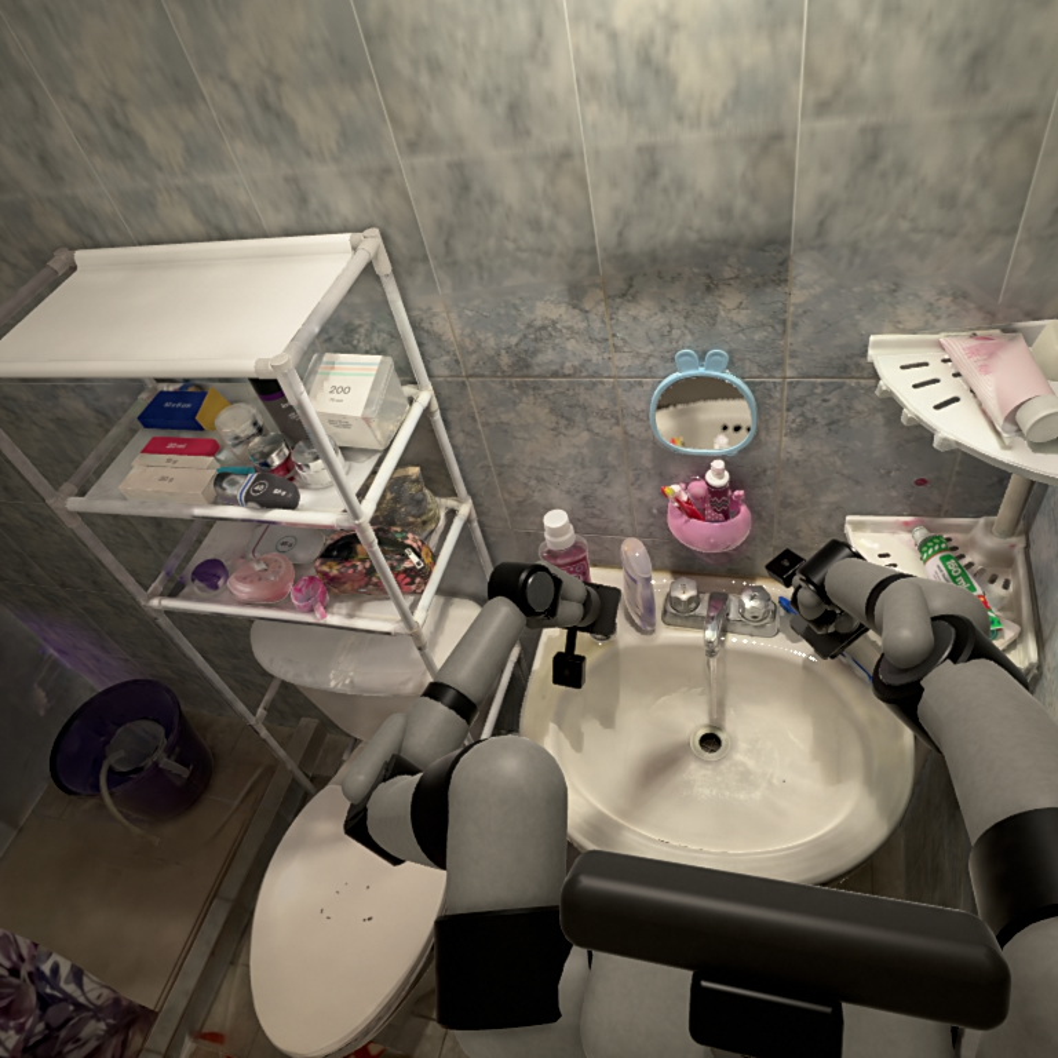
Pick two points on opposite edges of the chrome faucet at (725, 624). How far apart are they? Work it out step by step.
True size ≈ 16.2 cm
Endpoints: (665, 624), (779, 624)
Size in the image = 779 − 665 = 114 px
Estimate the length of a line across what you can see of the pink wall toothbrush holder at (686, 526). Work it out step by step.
True size ≈ 11.0 cm
Endpoints: (670, 530), (750, 517)
Size in the image = √((750 − 670)² + (530 − 517)²) = 81 px
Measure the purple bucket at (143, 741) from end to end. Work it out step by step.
True size ≈ 38.6 cm
Endpoints: (79, 706), (191, 808)
Size in the image = √((191 − 79)² + (808 − 706)²) = 151 px
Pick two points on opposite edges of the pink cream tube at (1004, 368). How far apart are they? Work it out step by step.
True size ≈ 6.9 cm
Endpoints: (972, 390), (1030, 352)
Size in the image = √((1030 − 972)² + (390 − 352)²) = 69 px
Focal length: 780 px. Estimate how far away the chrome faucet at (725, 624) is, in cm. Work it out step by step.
Depth = focal length × true size / size in the image = 780 × 16.2 / 114 = 110.8 cm
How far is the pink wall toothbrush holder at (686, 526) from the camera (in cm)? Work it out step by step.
Depth = focal length × true size / size in the image = 780 × 11.0 / 81 = 105.9 cm
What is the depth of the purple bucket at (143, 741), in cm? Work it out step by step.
Depth = focal length × true size / size in the image = 780 × 38.6 / 151 = 199.4 cm
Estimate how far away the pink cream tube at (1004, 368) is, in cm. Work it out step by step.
Depth = focal length × true size / size in the image = 780 × 6.9 / 69 = 78.0 cm
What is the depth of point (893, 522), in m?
1.022
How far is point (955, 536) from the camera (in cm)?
100.7
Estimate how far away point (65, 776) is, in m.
1.913
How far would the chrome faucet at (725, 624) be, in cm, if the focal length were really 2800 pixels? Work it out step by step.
Depth = focal length × true size / size in the image = 2800 × 16.2 / 114 = 397.9 cm
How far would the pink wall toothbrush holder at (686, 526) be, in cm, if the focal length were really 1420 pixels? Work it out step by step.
Depth = focal length × true size / size in the image = 1420 × 11.0 / 81 = 192.8 cm
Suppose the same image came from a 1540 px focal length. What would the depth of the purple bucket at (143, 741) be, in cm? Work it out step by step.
Depth = focal length × true size / size in the image = 1540 × 38.6 / 151 = 393.7 cm
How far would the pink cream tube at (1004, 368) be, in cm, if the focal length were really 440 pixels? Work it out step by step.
Depth = focal length × true size / size in the image = 440 × 6.9 / 69 = 44.0 cm
